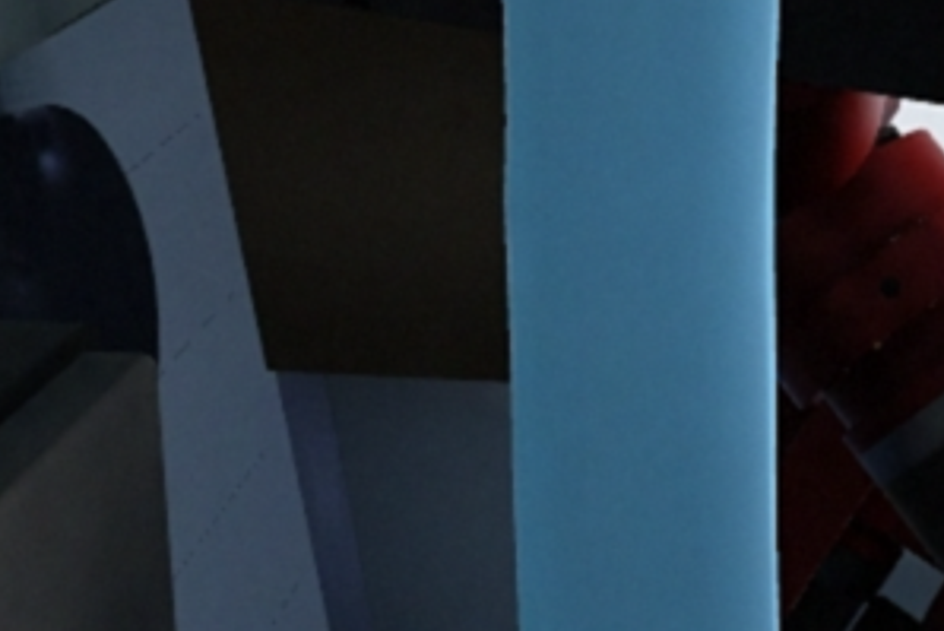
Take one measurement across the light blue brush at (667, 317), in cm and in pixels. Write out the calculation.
Real size: about 1.4 cm
Opposite edges: (510, 317), (775, 317)
Apparent size = 775 - 510 = 265 px
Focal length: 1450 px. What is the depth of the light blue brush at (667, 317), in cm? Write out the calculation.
Distance = focal length * real size / apparent size = 1450 * 1.4 / 265 = 7.7 cm
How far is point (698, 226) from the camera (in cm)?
7.3
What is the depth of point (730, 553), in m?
0.080
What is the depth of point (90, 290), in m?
1.714
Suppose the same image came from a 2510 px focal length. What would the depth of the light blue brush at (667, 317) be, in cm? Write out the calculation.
Distance = focal length * real size / apparent size = 2510 * 1.4 / 265 = 13.3 cm
